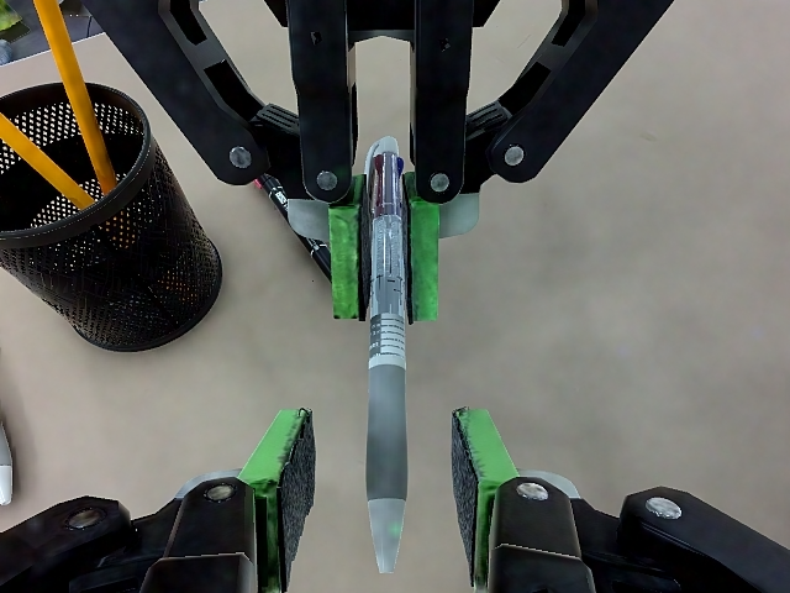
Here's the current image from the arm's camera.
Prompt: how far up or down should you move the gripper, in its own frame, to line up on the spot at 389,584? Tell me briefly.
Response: Shift 0.088 meters down.

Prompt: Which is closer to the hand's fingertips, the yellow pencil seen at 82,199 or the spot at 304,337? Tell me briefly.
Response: The answer is the spot at 304,337.

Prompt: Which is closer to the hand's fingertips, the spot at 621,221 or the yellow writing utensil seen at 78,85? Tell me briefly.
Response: The answer is the yellow writing utensil seen at 78,85.

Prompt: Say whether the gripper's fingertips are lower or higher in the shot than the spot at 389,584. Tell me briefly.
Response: In the shot, the gripper's fingertips appear higher than the spot at 389,584.

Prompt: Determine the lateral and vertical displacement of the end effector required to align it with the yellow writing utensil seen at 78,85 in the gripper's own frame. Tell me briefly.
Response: Go 0.126 meters left and 0.114 meters up.

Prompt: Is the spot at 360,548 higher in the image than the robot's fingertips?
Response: No.

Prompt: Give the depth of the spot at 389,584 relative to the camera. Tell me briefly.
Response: Maybe 0.203 meters.

